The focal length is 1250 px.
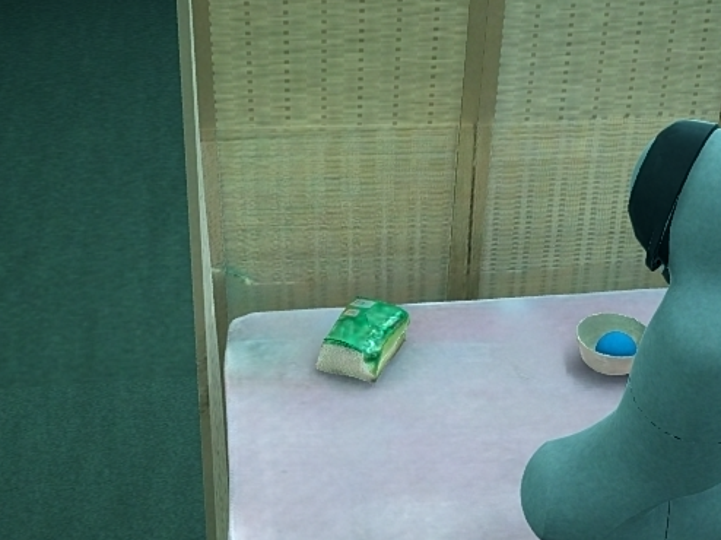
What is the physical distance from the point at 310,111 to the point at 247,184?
0.18 meters

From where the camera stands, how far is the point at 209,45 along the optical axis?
2.07 m

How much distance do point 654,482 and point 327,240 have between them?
1.31 meters

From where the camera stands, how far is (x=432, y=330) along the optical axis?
6.482 ft

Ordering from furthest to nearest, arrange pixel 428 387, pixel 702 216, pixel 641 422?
pixel 428 387 → pixel 641 422 → pixel 702 216

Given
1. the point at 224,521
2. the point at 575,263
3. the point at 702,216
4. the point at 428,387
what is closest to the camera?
the point at 702,216

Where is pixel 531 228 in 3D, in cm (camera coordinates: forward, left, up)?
(231.9, -31.9, 7.7)

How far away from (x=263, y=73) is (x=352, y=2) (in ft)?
0.63

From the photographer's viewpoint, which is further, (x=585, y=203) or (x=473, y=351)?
(x=585, y=203)

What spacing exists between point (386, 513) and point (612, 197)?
3.045 ft

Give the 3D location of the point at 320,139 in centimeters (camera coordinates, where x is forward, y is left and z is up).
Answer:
(218.4, 7.0, 22.7)

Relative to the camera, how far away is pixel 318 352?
75.73 inches

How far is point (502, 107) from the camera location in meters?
2.19

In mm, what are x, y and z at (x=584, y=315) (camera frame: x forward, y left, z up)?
(2012, -363, -74)

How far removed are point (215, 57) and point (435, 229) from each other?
0.52 meters

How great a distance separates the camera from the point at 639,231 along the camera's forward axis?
956mm

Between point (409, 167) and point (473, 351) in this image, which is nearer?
point (473, 351)

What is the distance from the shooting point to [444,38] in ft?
6.92

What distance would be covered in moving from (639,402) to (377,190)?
1.30 m

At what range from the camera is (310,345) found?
193.9 cm

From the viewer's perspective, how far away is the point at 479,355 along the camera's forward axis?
1.92 m

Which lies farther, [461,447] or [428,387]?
[428,387]

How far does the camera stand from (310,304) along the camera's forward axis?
2353 mm
